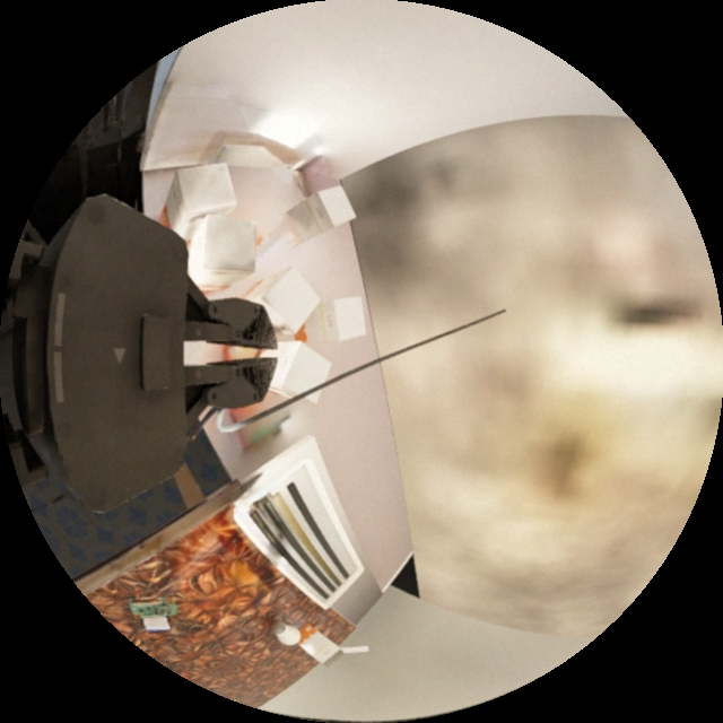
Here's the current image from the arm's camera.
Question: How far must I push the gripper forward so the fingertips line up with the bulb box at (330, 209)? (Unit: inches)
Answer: 2.7 in

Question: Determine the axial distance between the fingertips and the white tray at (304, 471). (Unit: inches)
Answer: 3.8 in

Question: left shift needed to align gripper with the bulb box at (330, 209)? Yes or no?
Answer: No

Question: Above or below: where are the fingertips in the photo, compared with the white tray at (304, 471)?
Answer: Above

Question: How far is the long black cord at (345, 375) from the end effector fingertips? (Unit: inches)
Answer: 2.6 in

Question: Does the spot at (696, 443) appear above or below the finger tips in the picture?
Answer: Below

